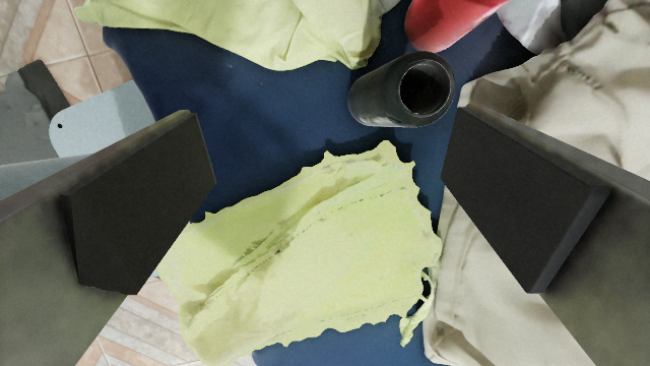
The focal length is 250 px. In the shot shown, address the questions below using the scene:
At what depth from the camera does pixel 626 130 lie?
195 mm

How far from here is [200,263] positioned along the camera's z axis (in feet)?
0.971

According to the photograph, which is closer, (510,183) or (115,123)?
(510,183)

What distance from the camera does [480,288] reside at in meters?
0.277

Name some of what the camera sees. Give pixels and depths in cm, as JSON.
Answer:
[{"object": "yellow green fabric strip", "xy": [409, 324], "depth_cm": 33.2}, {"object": "black thread cone", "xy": [371, 103], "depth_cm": 19.0}]

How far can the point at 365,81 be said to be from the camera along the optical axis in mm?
209

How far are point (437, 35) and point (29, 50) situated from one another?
4.656 ft

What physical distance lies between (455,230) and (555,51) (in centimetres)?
18.3

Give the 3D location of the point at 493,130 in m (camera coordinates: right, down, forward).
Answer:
(0.044, -0.014, 0.067)

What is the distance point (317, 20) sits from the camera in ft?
0.763

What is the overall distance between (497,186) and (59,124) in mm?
933

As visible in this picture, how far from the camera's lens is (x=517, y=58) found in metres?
0.269

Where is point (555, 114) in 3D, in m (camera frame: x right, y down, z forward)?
(0.185, -0.055, 0.204)

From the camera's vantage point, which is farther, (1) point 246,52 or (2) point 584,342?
(1) point 246,52

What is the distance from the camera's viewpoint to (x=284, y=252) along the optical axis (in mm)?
287

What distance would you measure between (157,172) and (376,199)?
0.236m

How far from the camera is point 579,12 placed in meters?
0.209

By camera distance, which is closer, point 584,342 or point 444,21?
point 584,342
